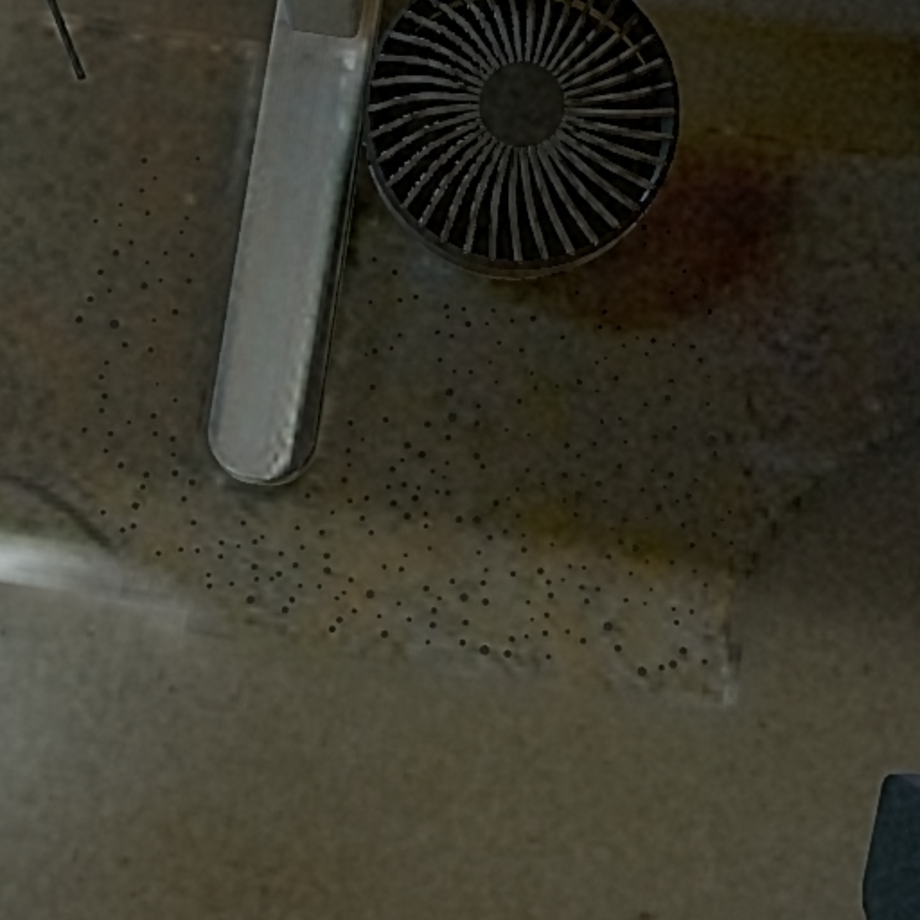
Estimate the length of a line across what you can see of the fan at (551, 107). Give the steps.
Real size: about 20.8 cm
Edge pixels: (366, 154), (675, 77)
Apparent size = sqrt((675 - 366)^2 + (154 - 77)^2) = 318 px
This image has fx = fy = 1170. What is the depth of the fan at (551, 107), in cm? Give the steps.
Depth = focal length * real size / apparent size = 1170 * 20.8 / 318 = 76.5 cm
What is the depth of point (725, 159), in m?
0.839
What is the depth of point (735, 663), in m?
0.778
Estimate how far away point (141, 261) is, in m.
0.822
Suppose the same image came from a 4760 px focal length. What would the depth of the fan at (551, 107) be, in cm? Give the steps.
Depth = focal length * real size / apparent size = 4760 * 20.8 / 318 = 311.3 cm
